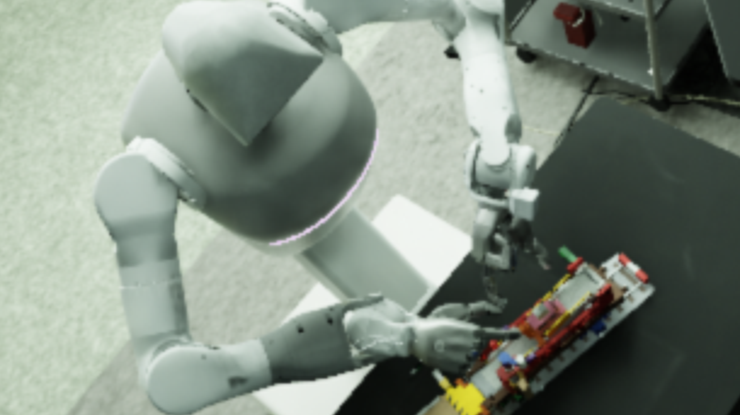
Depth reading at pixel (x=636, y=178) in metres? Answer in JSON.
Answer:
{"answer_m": 1.86}
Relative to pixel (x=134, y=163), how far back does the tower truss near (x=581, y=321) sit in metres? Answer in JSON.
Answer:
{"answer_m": 0.23}
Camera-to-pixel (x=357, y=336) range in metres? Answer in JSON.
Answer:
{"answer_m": 1.53}
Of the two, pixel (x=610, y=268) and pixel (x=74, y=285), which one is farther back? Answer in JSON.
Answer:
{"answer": "pixel (x=74, y=285)"}
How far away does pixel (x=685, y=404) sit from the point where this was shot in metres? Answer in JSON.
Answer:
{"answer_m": 1.59}
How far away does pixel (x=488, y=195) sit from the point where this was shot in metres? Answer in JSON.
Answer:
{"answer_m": 1.57}
